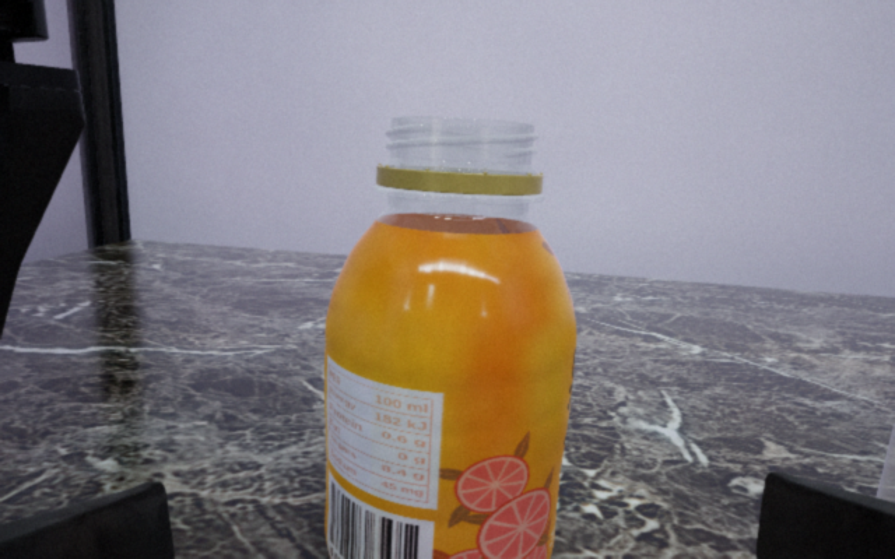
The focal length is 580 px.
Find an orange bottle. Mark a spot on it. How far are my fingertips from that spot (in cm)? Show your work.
Where the fingertips would meet: at (464, 523), depth ≈ 9.1 cm
Orange bottle: at (411, 439), depth ≈ 12.4 cm
Ahead = object depth − fingertip depth = 12.4 − 9.1 = 3.3 cm
Right of the fingertips ≈ -1.0 cm
Down from the fingertips ≈ -0.4 cm
Total distance = √(ahead² + right² + down²) = √(3.3² + (-1.0)² + (-0.4)²) = 3.5 cm
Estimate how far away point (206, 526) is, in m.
0.168
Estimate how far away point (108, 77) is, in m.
0.609
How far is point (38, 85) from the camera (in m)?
0.137
